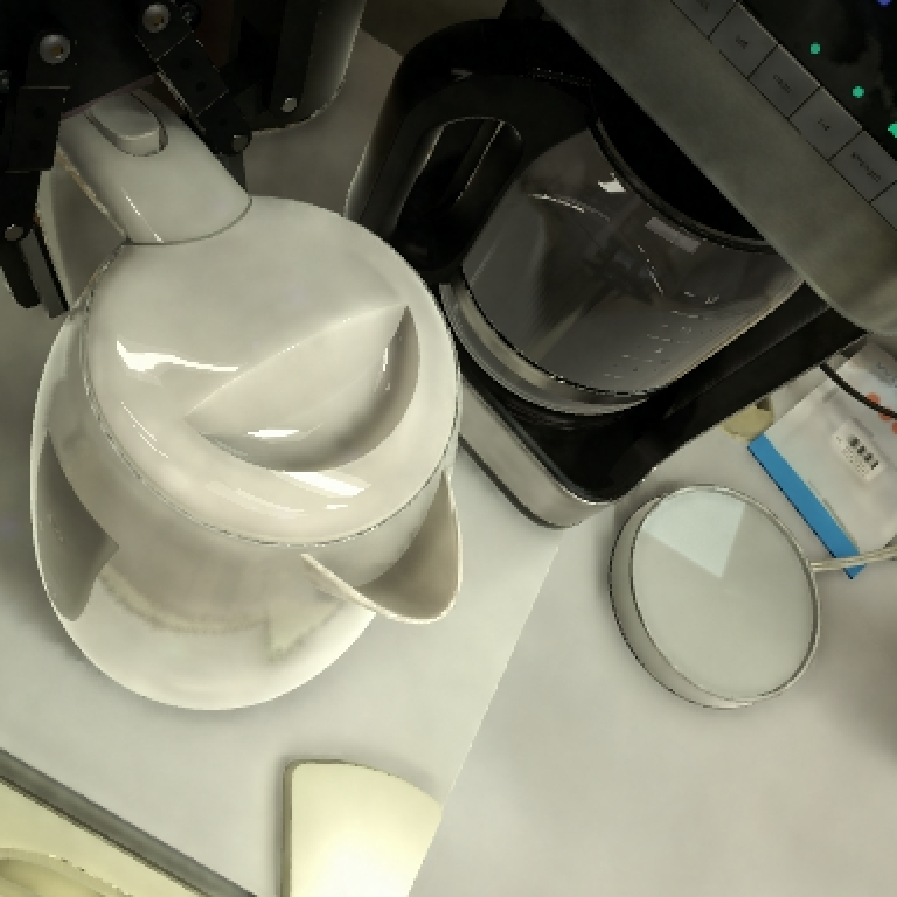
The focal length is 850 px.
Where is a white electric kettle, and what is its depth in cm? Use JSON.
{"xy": [290, 522], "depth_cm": 21.6}
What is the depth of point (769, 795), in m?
0.591
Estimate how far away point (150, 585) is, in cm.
24.0
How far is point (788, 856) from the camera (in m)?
0.579
